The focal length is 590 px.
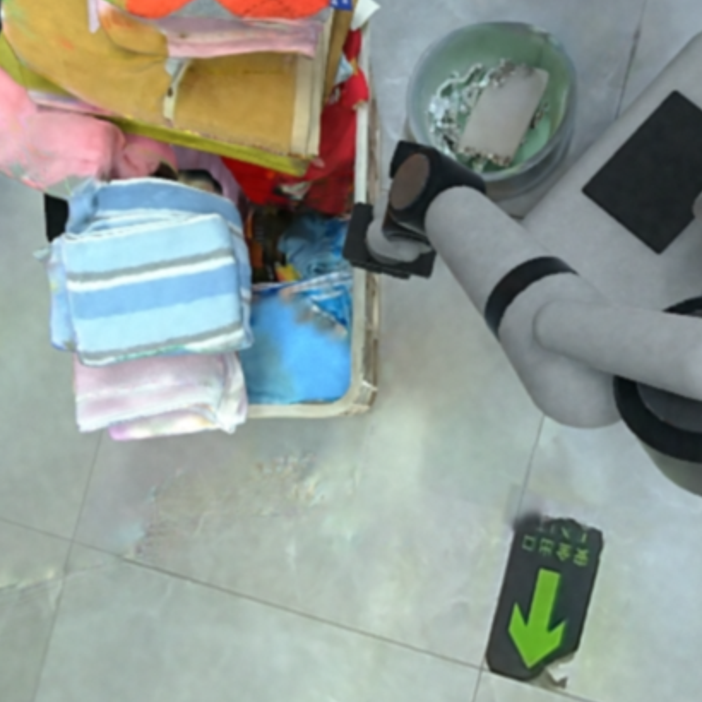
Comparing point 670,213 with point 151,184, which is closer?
point 151,184

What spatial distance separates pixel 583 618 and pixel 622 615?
6.6 cm

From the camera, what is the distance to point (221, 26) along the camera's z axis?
23.59 inches

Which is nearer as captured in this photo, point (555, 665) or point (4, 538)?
point (555, 665)

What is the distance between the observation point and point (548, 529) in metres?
1.021

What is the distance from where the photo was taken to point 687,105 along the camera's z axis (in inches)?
34.72

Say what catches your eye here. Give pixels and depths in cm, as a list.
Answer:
- beige tapered slab (524,86): 106.3 cm
- plastic basket (360,367): 78.9 cm
- striped towel (213,317): 64.4 cm

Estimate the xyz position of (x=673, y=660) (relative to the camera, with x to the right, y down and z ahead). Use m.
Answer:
(0.549, 0.526, 0.967)

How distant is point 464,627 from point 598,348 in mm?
887

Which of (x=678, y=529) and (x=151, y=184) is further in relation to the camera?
(x=678, y=529)

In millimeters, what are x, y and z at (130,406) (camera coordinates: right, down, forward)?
(-258, 66, 695)

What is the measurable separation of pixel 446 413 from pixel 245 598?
19.96 inches

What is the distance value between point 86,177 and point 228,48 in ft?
0.710

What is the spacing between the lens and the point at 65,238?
0.645m

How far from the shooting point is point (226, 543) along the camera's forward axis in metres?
1.097

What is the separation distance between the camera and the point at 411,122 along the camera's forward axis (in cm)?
105.6

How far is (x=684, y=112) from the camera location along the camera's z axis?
0.881m

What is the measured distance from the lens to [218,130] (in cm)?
65.1
